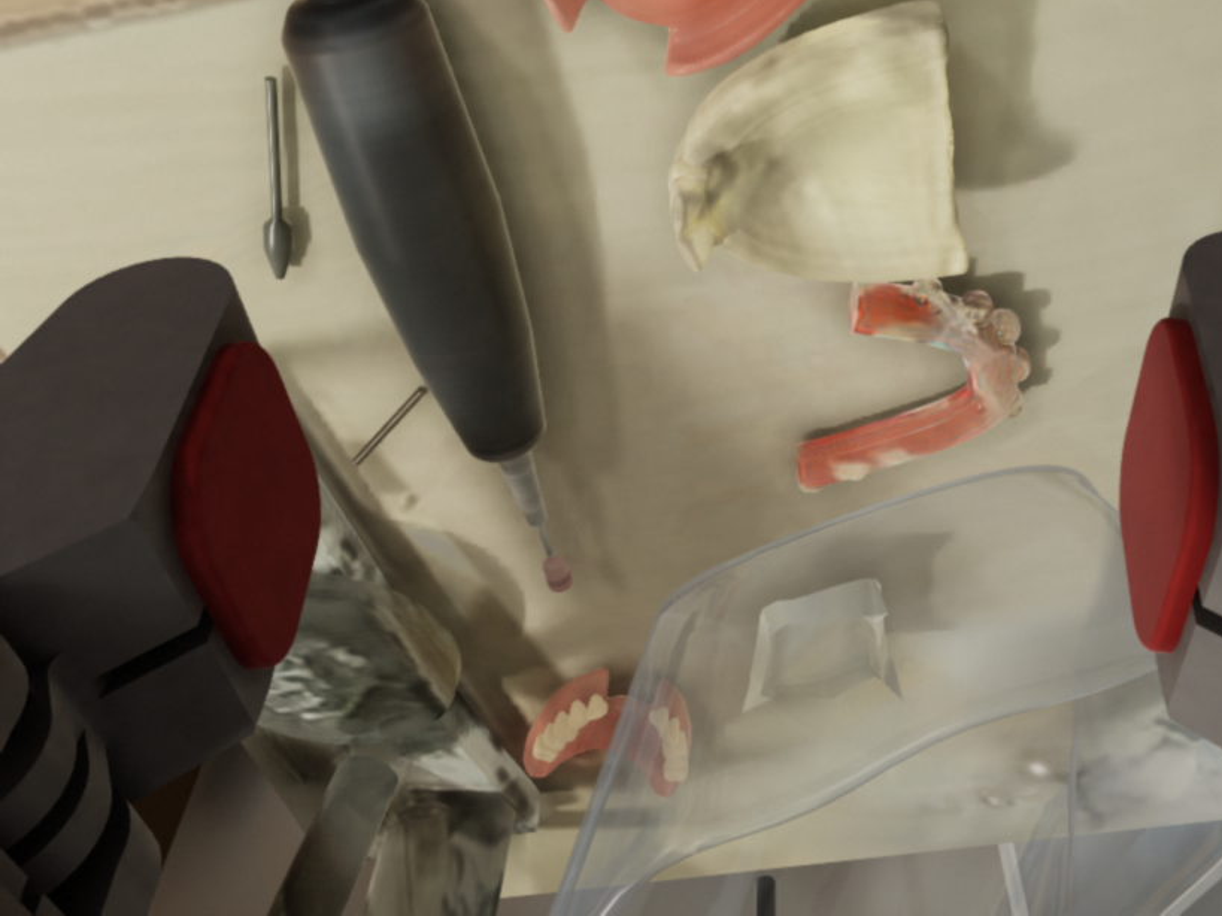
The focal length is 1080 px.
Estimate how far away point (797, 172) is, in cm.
21.5
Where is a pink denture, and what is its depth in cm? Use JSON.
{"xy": [816, 460], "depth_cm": 27.7}
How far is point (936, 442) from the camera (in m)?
0.27
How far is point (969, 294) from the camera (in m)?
0.25
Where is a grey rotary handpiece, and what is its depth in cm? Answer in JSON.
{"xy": [406, 103], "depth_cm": 19.6}
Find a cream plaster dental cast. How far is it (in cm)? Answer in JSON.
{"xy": [836, 106], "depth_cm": 20.3}
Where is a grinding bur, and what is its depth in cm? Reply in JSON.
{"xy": [279, 243], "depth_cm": 23.7}
